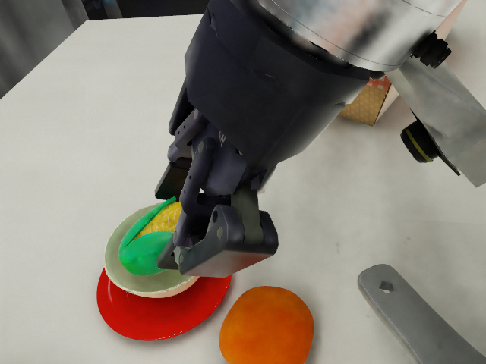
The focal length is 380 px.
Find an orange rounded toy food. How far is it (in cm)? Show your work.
Pixel: (258, 320)
Edges: (221, 324), (313, 324)
Apparent size = 313 − 221 = 92 px
True size ≈ 5.6 cm
Distance from the camera = focal length × true size / apparent size = 380 × 5.6 / 92 = 23.1 cm
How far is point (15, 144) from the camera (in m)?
0.46
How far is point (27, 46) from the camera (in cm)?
75.3
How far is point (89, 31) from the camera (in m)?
0.69
